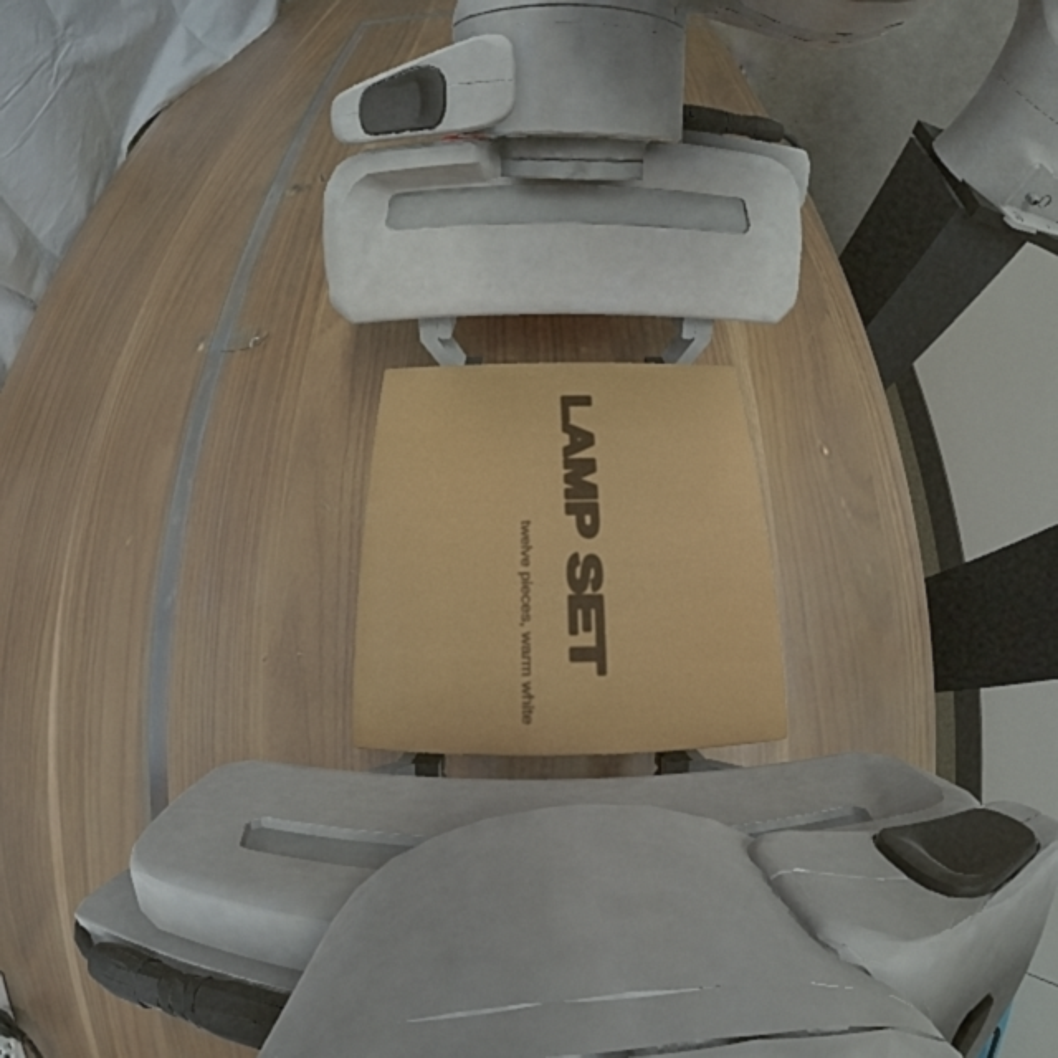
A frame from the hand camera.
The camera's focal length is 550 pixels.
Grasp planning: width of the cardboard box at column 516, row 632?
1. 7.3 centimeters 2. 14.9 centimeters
2. 14.9 centimeters
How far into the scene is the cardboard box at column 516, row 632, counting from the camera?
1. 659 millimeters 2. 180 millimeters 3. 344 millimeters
2. 180 millimeters
